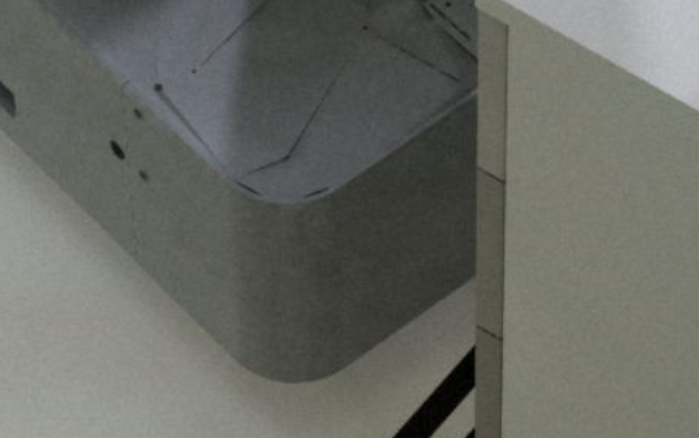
How far do you reckon the surface at (224, 281) is from the surface at (156, 7)?
a: 1.2 feet b: 0.6 feet
Answer: b
How far is the surface at (435, 198) from me, looking through this camera?
a: 24.6 feet b: 6.1 feet c: 9.7 feet d: 15.5 feet
Answer: c
Determine whether the surface at (151, 192) is located at a distance greater than 4.4 feet from the camera.
a: No b: Yes
Answer: b
How far away from the viewer does the surface at (224, 281) sit?
a: 15.0 feet b: 6.3 feet c: 9.8 feet d: 4.1 feet
Answer: c
Give me the range from the camera to the surface at (506, 44).
a: 8.2 feet b: 4.4 feet
Answer: a
Say the depth of the surface at (156, 7).
a: 9.8 feet b: 16.6 feet
Answer: a
